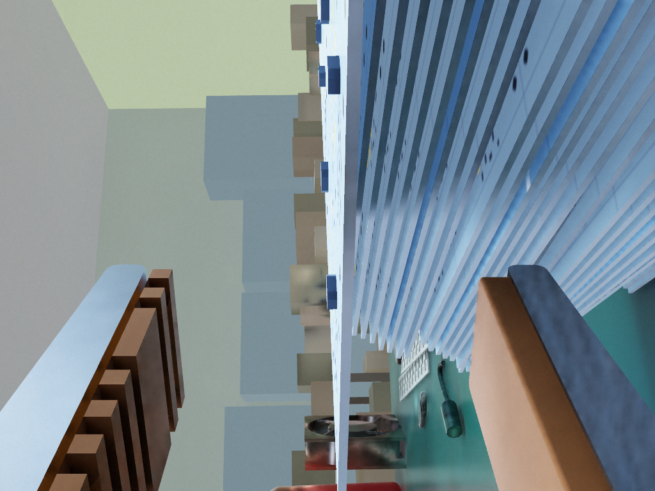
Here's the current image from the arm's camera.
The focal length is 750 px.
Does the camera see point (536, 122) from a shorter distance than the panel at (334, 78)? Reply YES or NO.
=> NO
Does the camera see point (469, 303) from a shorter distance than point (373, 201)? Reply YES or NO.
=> NO
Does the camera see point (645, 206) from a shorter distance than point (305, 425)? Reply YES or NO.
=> YES
